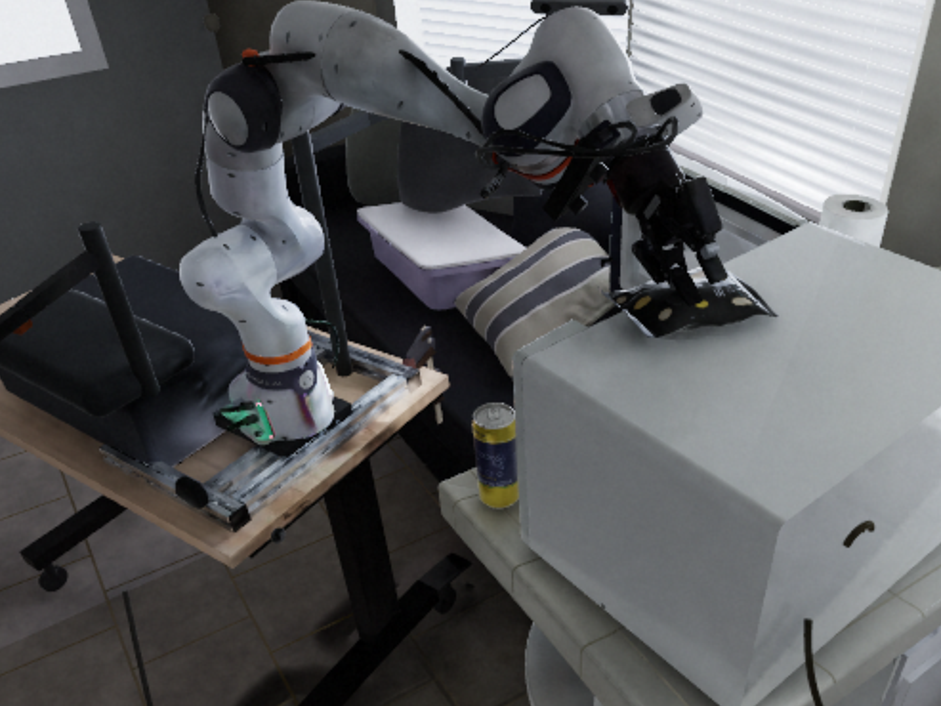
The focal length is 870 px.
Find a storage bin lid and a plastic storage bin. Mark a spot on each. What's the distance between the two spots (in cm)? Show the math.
Storage bin lid: at (439, 233), depth ≈ 261.5 cm
Plastic storage bin: at (445, 285), depth ≈ 252.7 cm
Difference in the image plane ≈ 17.5 cm
Depth difference = 261.5 - 252.7 = 8.8 cm
Straight-line distance = √(difference in the image plane² + depth difference²) = √(17.5² + 8.8²) = 19.6 cm
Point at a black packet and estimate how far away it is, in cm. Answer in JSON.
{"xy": [737, 304], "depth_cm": 98.1}
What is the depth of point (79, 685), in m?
2.125
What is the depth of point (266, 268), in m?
1.389
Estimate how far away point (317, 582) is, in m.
2.371
